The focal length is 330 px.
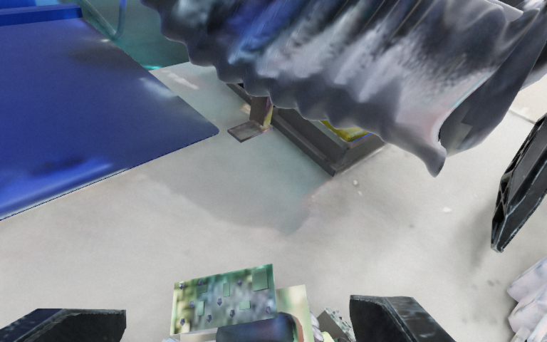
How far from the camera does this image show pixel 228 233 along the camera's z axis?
18.5 cm

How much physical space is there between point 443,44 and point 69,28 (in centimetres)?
37.7

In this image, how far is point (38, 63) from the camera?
284 millimetres

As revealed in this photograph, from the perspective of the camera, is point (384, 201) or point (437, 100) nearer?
point (437, 100)

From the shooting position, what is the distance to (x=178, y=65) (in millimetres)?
322

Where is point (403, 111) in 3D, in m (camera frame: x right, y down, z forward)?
(0.039, -0.018, 0.100)

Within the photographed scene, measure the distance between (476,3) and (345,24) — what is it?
39mm

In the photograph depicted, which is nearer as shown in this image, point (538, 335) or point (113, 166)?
point (538, 335)

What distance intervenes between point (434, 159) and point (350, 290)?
3.35 inches

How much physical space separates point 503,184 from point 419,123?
112 millimetres

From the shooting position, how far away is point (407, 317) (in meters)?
0.062

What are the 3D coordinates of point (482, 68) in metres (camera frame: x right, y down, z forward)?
(0.060, -0.029, 0.094)

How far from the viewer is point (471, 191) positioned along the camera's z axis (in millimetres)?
246

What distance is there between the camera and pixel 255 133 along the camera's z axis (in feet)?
0.833

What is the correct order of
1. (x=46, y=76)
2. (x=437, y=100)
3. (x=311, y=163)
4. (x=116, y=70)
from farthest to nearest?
1. (x=116, y=70)
2. (x=46, y=76)
3. (x=311, y=163)
4. (x=437, y=100)

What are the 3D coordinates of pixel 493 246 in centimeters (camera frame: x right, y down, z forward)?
(11.2, 3.8, 16.9)

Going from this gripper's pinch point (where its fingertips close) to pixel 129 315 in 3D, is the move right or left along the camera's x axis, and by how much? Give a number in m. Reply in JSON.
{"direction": "left", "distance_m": 0.052}

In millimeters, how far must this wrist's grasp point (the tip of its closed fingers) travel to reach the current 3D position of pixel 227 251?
77

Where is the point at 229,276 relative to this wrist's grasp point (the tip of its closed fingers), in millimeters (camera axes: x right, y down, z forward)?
(-2, -12, -2)

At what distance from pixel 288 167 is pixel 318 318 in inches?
4.57

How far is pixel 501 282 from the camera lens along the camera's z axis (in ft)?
0.618

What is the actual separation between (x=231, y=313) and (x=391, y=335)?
4.4 cm

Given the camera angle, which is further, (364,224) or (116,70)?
(116,70)

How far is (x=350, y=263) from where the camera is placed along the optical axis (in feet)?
0.599

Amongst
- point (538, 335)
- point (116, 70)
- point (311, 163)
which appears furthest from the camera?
point (116, 70)

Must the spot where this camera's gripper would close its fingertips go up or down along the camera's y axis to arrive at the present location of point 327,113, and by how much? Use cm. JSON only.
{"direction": "up", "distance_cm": 6.5}

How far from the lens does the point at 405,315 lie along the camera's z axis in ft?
0.206
